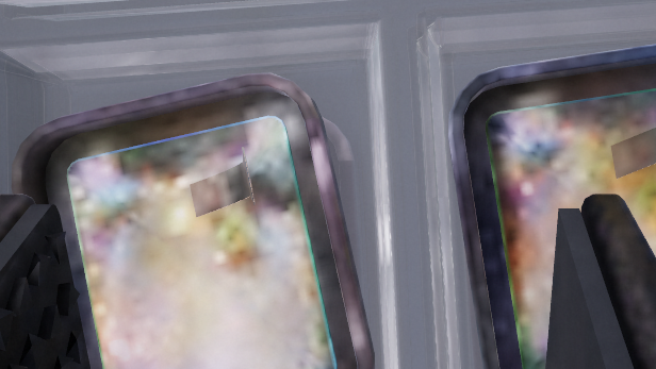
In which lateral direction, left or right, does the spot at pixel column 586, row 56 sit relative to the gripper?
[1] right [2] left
[1] right

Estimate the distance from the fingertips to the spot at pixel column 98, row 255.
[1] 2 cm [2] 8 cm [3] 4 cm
[3] 4 cm

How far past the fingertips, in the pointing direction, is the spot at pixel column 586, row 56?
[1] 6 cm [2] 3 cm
[2] 3 cm

